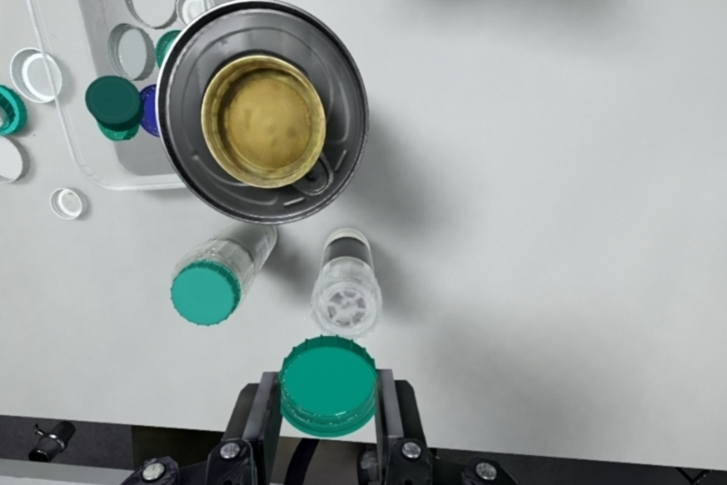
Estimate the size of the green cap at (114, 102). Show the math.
Physical size ≈ 4.0 cm
Endpoints: (97, 120), (133, 84)
Size in the image = √((133 - 97)² + (120 - 84)²) = 51 px
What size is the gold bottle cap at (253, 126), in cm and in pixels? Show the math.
Physical size ≈ 4.0 cm
Endpoints: (209, 149), (318, 94)
Size in the image = √((318 - 209)² + (149 - 94)²) = 122 px
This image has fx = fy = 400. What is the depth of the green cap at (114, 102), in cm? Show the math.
Distance = focal length × physical size / size in the image = 400 × 4.0 / 51 = 31.4 cm
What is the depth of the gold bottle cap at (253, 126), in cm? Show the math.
Distance = focal length × physical size / size in the image = 400 × 4.0 / 122 = 13.1 cm
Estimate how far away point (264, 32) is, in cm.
13.4
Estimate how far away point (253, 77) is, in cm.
13.4
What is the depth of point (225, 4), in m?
0.128
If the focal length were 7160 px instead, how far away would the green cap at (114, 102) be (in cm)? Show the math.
Distance = focal length × physical size / size in the image = 7160 × 4.0 / 51 = 561.6 cm
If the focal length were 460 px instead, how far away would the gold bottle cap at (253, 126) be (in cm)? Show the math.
Distance = focal length × physical size / size in the image = 460 × 4.0 / 122 = 15.1 cm
